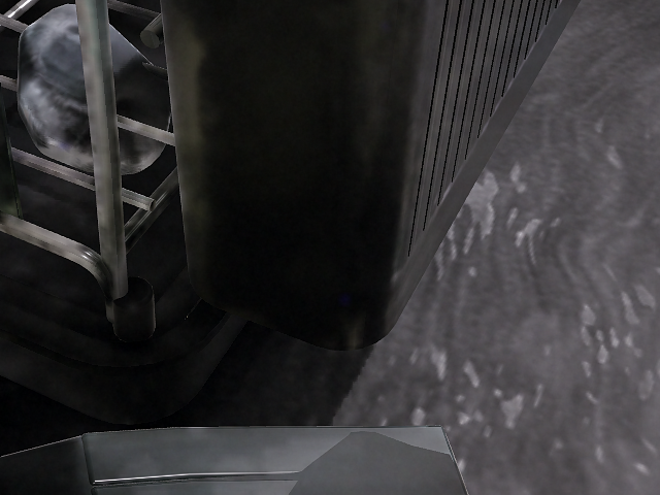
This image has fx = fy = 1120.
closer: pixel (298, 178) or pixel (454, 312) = pixel (298, 178)
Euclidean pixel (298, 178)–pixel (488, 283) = 5 inches
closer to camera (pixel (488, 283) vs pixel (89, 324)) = pixel (89, 324)
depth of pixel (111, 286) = 11 inches
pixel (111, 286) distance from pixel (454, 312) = 5 inches
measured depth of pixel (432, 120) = 9 inches
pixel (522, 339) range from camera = 13 inches
